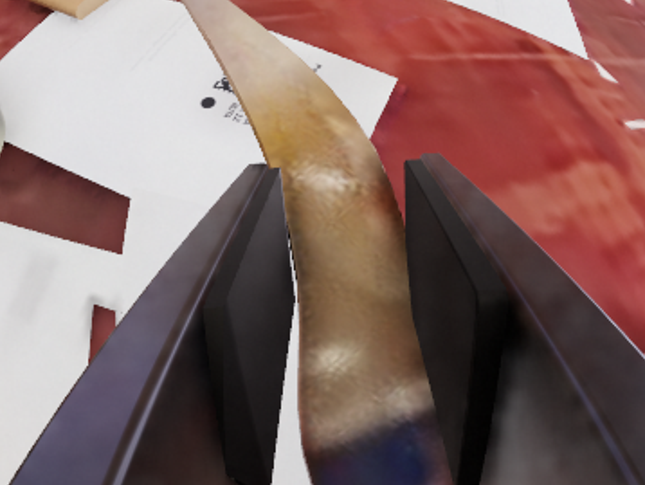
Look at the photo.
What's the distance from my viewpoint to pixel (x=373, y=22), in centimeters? 29.1 cm.
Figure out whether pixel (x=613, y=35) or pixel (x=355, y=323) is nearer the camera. Pixel (x=355, y=323).
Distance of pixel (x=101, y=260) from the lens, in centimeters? 17.9 cm.
